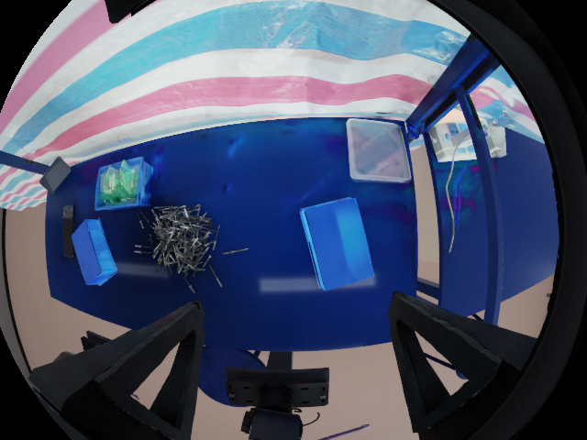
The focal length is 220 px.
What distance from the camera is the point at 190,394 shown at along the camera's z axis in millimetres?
61

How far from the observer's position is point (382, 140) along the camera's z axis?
383mm

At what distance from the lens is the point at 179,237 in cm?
36.1

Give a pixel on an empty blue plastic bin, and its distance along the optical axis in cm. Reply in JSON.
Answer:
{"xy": [337, 260], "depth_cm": 32.5}

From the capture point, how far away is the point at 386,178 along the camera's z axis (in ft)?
1.239

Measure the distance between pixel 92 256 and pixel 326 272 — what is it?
0.503m

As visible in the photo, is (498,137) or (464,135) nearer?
(464,135)

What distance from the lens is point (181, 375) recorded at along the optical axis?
0.065 m

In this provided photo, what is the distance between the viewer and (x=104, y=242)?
37.0cm

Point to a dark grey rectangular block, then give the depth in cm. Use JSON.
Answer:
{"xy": [55, 180], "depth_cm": 36.3}

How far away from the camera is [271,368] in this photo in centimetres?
39.7

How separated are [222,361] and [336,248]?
63.8 cm

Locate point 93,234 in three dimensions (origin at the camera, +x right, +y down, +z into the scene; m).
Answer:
(-0.461, 0.033, 0.342)

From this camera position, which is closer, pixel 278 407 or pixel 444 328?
pixel 444 328

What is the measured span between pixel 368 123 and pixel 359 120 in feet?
0.062

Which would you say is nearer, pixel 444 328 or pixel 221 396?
pixel 444 328

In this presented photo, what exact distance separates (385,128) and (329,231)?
0.250 metres

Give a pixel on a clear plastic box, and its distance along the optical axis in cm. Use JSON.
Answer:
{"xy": [390, 163], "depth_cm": 38.0}

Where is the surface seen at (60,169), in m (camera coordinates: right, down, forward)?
(-0.699, -0.152, 0.355)

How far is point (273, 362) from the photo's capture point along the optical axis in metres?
0.420
